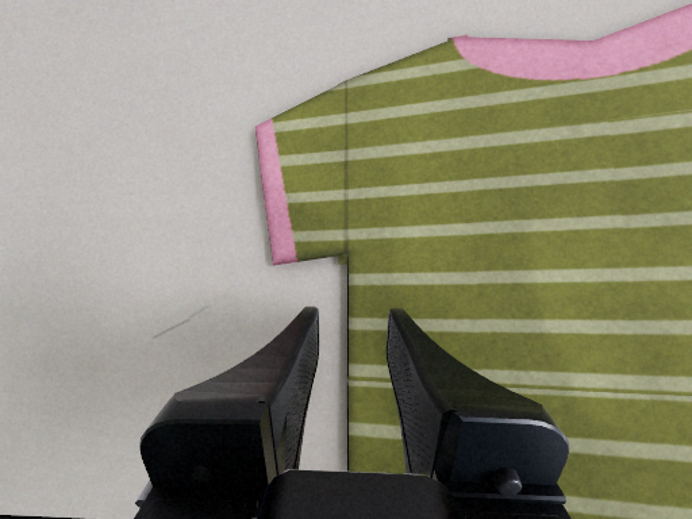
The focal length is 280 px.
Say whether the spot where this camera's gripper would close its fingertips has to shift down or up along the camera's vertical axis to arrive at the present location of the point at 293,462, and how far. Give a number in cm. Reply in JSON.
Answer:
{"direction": "down", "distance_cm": 3.0}

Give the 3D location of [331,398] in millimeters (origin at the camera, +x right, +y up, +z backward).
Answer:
(-8, -82, -163)

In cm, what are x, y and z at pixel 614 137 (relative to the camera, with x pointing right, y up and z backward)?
(14.5, 6.6, -14.9)

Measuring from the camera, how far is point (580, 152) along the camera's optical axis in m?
0.151

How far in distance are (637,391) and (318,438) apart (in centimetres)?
16.4

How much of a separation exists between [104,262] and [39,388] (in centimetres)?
10.2

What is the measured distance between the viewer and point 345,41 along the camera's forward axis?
19.5 centimetres

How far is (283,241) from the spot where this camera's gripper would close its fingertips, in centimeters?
8.0

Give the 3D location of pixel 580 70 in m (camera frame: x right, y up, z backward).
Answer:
(0.134, 0.108, -0.157)

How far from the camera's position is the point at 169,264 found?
0.645 feet

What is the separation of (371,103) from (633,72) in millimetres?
145

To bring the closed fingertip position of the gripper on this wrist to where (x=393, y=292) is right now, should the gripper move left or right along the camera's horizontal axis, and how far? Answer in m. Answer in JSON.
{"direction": "right", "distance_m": 0.024}

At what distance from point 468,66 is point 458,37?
0.88 inches

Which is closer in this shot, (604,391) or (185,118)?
(604,391)

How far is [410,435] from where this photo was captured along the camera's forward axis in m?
0.083

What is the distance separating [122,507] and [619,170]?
1.173ft

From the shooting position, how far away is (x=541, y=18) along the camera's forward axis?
0.171 metres

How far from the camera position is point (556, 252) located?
5.77 inches

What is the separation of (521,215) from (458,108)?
75mm

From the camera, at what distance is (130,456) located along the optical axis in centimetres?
18.1

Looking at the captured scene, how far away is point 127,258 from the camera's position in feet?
0.669

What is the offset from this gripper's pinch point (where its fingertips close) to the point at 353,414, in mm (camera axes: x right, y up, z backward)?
(1, -57, -30)

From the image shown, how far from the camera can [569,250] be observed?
0.477ft

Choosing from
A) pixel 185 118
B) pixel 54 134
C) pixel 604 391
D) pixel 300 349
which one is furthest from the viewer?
pixel 54 134

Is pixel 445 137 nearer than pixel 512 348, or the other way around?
pixel 512 348

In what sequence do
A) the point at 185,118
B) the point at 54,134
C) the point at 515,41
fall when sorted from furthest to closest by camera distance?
the point at 54,134 → the point at 185,118 → the point at 515,41

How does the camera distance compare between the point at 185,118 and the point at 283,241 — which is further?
the point at 185,118
